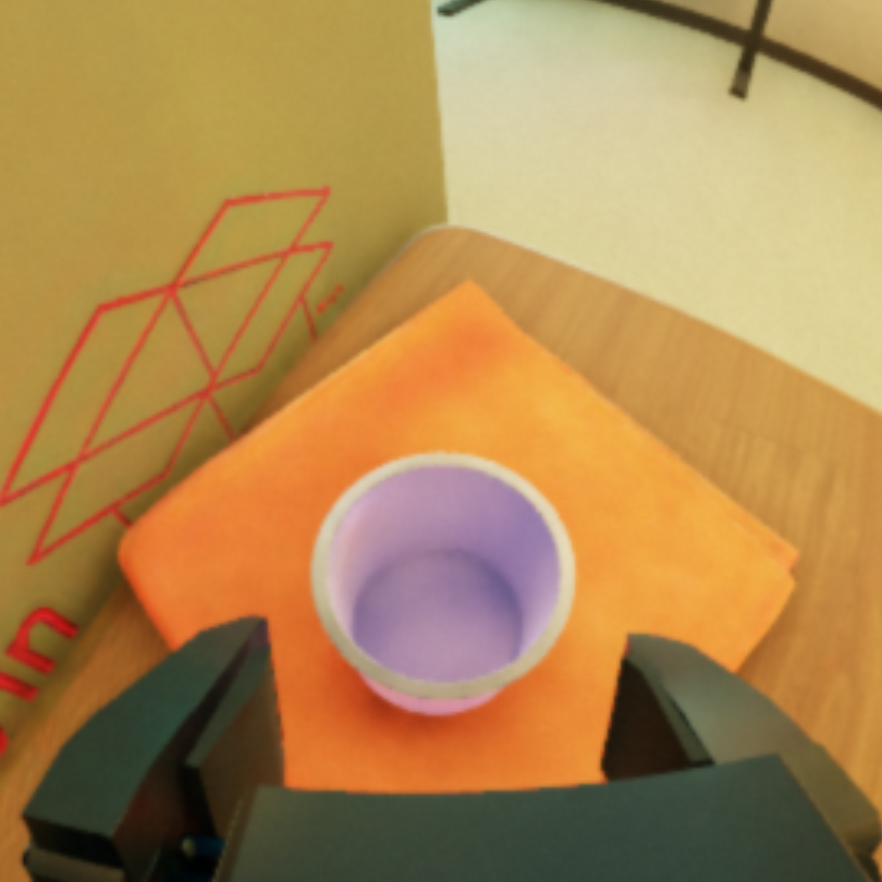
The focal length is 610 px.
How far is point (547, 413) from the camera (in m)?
0.183
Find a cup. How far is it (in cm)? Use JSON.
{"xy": [423, 547], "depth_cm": 15.6}
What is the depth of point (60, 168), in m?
0.105
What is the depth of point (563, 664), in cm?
14.2
